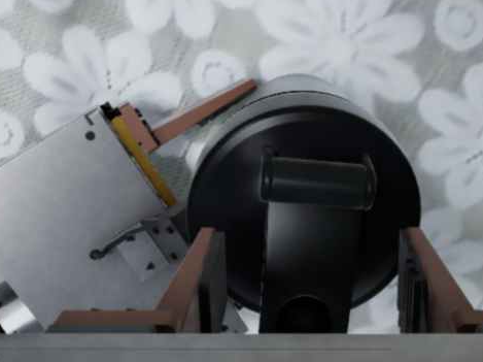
The surface at <60, 268>: lateral and vertical shift needed to align the TCP?
12.2 cm left, then 5.1 cm down
How far am I from the surface at <82, 199>, measured at the fingertips?
15.7 cm
How much does the wrist need to advance for the fingertips to be even with the surface at <60, 268>?
10.1 cm
